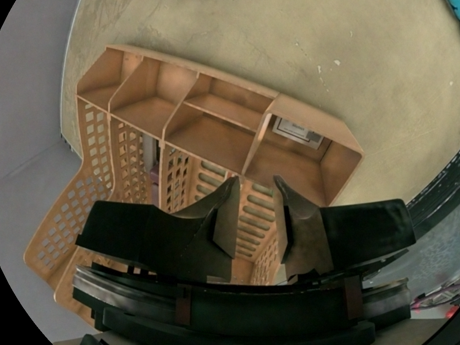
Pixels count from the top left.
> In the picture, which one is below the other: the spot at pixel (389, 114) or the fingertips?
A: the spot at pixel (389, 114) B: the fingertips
B: the fingertips
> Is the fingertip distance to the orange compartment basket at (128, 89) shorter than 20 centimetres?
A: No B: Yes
B: Yes
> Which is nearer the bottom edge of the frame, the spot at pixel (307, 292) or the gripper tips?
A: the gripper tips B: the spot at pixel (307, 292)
B: the spot at pixel (307, 292)
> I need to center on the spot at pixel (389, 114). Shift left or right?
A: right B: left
A: right
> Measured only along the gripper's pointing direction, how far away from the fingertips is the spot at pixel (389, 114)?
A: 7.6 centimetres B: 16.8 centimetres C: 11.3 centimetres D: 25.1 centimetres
A: 7.6 centimetres
